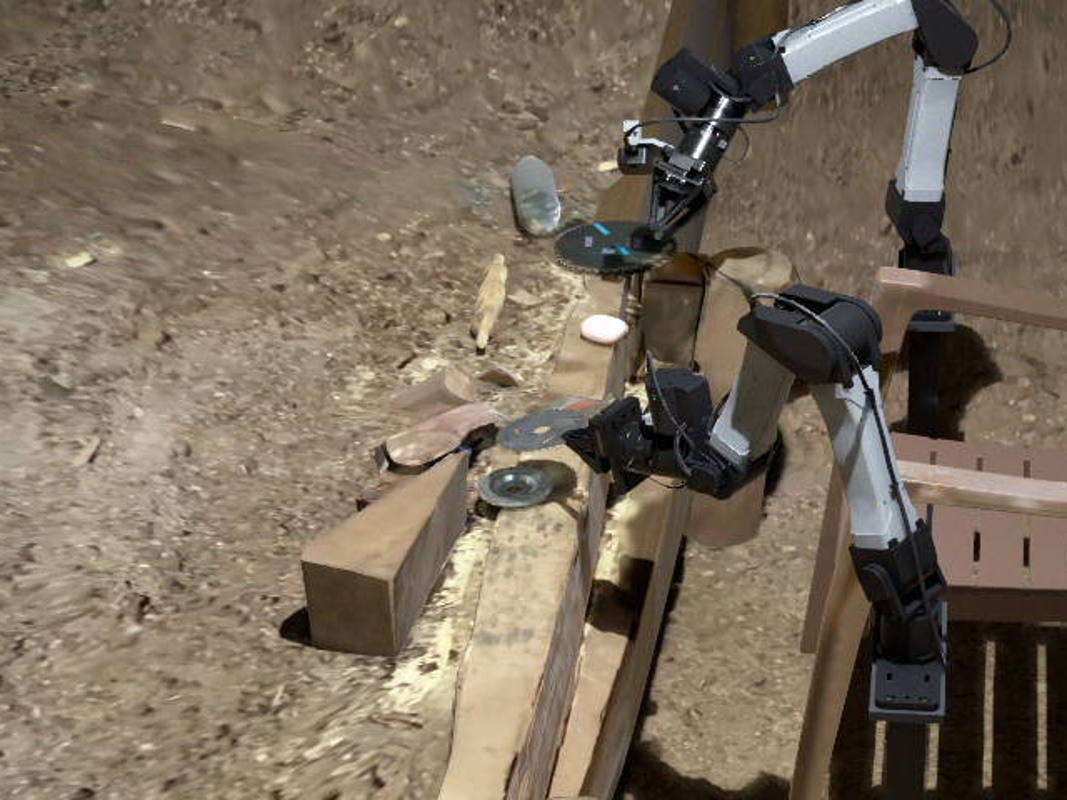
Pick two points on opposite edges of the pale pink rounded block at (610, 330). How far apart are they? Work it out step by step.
Physical size ≈ 6.5 cm
Edge pixels: (580, 330), (628, 330)
Size in pixels = 628 - 580 = 48 px
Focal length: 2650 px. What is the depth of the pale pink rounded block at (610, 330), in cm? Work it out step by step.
Depth = focal length · physical size / size in pixels = 2650 · 6.5 / 48 = 358.9 cm
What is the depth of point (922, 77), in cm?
346.4
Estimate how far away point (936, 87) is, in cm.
346.6
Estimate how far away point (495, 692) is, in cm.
289.7
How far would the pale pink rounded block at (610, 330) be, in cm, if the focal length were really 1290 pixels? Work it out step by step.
Depth = focal length · physical size / size in pixels = 1290 · 6.5 / 48 = 174.7 cm
